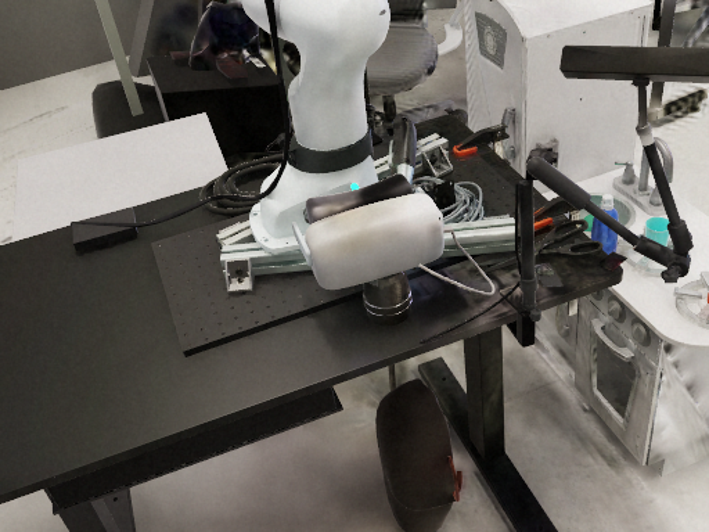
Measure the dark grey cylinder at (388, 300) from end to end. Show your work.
Actual size ≈ 6.7 cm
Edges: (365, 308), (411, 294)
Size in pixels = √((411 − 365)² + (308 − 294)²) = 48 px
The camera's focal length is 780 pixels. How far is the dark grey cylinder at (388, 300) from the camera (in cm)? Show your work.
Distance from the camera = focal length × actual size / size in pixels = 780 × 6.7 / 48 = 108.9 cm
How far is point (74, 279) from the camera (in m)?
1.32
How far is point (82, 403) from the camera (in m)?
1.08
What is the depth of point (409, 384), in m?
1.52
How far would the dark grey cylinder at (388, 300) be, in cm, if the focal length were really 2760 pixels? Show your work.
Distance from the camera = focal length × actual size / size in pixels = 2760 × 6.7 / 48 = 385.2 cm
